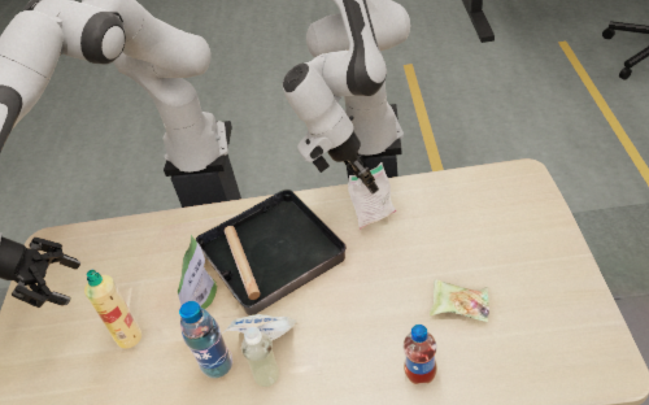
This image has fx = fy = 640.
Question: In this picture, how far from the camera is the yellow bottle @ (114, 314)?
Answer: 133 centimetres

Question: i need the depth for the black tray @ (290, 242)
Answer: 158 centimetres

Question: Now determine: the wooden rolling pin @ (247, 282) or the blue bottle @ (201, 332), which is farther from the camera?
Answer: The wooden rolling pin

Question: For this image, determine the depth of the green snack bag @ (475, 306).
Answer: 136 centimetres

